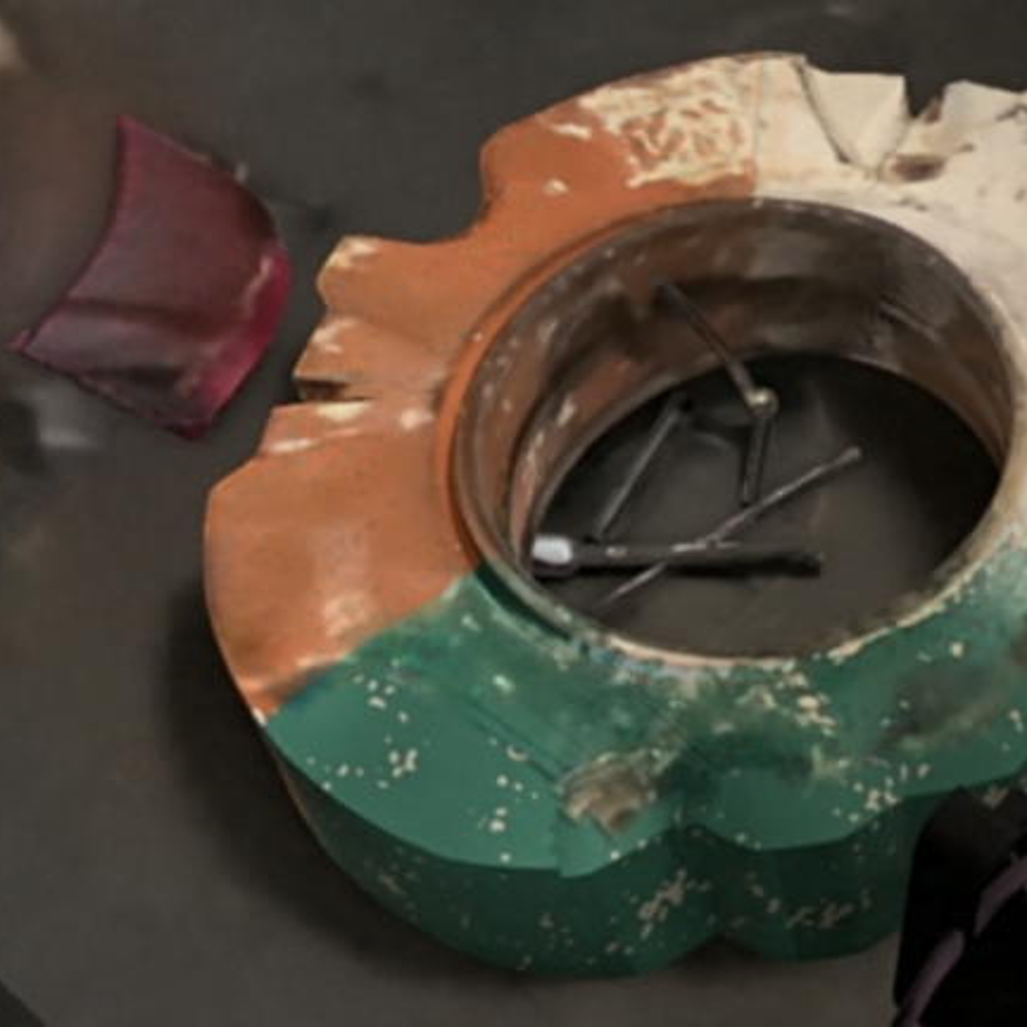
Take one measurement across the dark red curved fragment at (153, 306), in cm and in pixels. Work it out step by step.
True size: about 15.9 cm
Endpoints: (108, 398), (222, 171)
Size in the image = sqrt((222 - 108)^2 + (398 - 171)^2) = 254 px
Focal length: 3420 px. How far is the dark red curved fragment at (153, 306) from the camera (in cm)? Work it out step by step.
Depth = focal length * true size / size in the image = 3420 * 15.9 / 254 = 214.1 cm
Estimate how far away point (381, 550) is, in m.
1.730
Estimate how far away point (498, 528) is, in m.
1.750
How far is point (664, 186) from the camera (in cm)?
181.8
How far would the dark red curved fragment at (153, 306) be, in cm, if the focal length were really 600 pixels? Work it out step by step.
Depth = focal length * true size / size in the image = 600 * 15.9 / 254 = 37.6 cm
